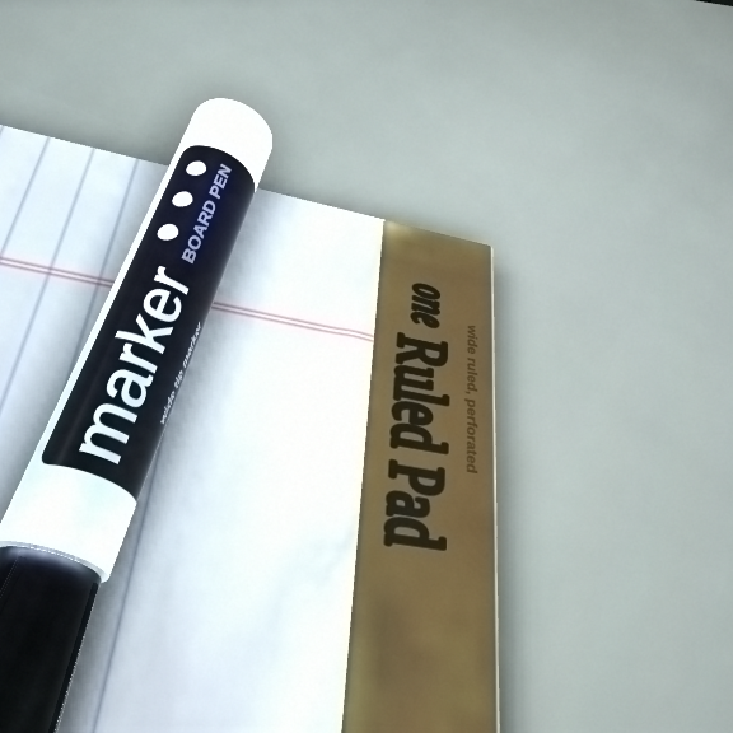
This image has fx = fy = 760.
width of the black white cylinder seen at (194, 197)? Answer in inches.
~0.6 inches
Find the distance between the black white cylinder seen at (194, 197) and the camera. Answer in inches.
~5.4 inches
